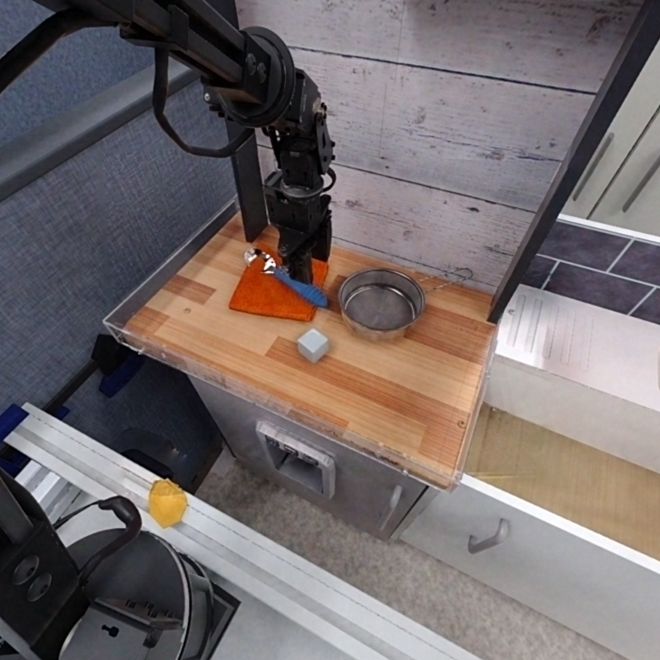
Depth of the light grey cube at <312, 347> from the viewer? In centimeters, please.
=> 41
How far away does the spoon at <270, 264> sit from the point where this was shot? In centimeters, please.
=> 50
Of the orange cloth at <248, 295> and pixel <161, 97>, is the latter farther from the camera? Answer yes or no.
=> No.
